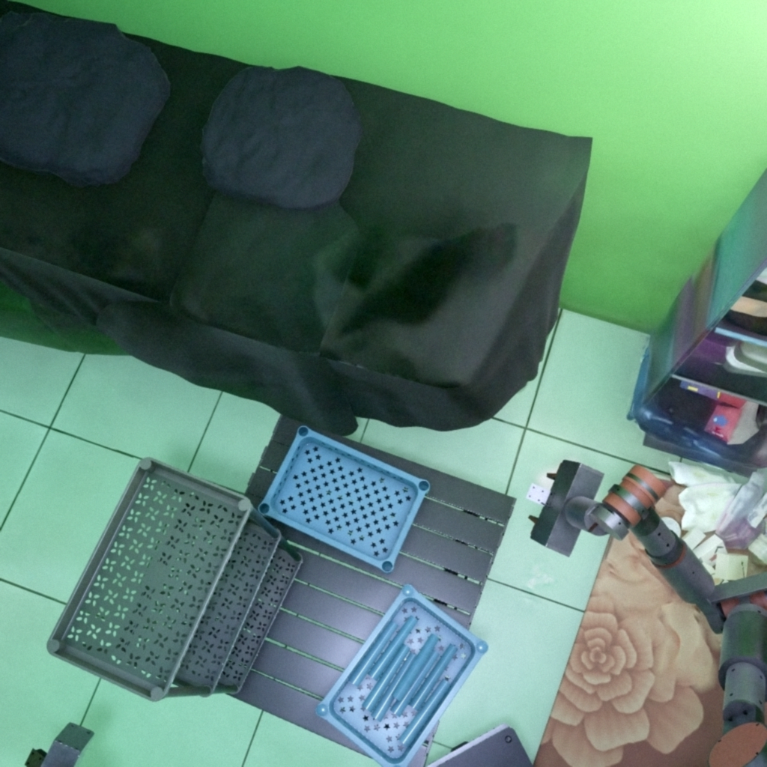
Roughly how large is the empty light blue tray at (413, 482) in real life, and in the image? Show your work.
True size ~ 27.4 cm
Edges: (280, 467), (409, 528)
Size in the image = sqrt((409 - 280)**2 + (528 - 467)**2) = 143 px
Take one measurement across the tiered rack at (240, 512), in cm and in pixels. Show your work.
True size ~ 28.3 cm
Edges: (131, 692), (229, 489)
Size in the image = sqrt((229 - 131)**2 + (692 - 489)**2) = 225 px
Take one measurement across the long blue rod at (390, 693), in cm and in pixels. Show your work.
True size ~ 13.1 cm
Edges: (375, 718), (415, 654)
Size in the image = sqrt((415 - 375)**2 + (718 - 654)**2) = 75 px
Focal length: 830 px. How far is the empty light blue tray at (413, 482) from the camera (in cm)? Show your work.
Distance from the camera = focal length * true size / size in the image = 830 * 27.4 / 143 = 159.0 cm
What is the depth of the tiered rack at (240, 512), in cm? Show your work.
Distance from the camera = focal length * true size / size in the image = 830 * 28.3 / 225 = 104.4 cm
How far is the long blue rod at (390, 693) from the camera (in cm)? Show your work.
Distance from the camera = focal length * true size / size in the image = 830 * 13.1 / 75 = 145.0 cm
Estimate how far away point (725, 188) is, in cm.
157.4
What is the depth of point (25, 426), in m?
2.213
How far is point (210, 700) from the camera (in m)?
1.984
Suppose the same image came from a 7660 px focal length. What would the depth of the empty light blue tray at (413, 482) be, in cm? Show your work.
Distance from the camera = focal length * true size / size in the image = 7660 * 27.4 / 143 = 1467.7 cm
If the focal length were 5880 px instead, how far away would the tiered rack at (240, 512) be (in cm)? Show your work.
Distance from the camera = focal length * true size / size in the image = 5880 * 28.3 / 225 = 739.6 cm
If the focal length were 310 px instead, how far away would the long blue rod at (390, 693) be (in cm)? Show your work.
Distance from the camera = focal length * true size / size in the image = 310 * 13.1 / 75 = 54.1 cm
